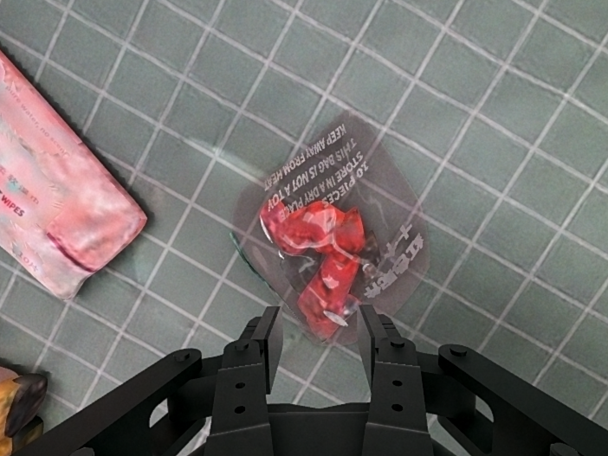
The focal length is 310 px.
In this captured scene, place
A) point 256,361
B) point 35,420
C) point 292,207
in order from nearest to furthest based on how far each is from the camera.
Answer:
point 256,361 < point 292,207 < point 35,420

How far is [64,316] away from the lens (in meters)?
0.251

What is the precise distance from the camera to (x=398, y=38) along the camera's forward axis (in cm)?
20.9

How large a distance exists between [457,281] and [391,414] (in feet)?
0.595

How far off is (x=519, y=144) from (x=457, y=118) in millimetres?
46

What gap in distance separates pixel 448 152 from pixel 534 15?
0.105 meters

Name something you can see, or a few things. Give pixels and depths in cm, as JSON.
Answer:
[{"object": "clear bag", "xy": [352, 197], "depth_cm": 19.9}]

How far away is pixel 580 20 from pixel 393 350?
255mm

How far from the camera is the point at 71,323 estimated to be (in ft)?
0.822

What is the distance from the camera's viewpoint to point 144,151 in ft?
0.761

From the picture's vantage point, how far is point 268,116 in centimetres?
22.2

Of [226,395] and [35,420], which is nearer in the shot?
[226,395]

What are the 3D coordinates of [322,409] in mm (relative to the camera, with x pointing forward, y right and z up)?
(79, 5, -46)

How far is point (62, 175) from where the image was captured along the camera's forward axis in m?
0.215

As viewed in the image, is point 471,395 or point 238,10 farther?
point 238,10

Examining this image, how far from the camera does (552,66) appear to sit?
7.99 inches

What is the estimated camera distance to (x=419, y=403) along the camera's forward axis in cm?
7.0

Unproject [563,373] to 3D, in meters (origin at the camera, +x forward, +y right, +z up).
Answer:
(0.223, 0.191, -0.107)
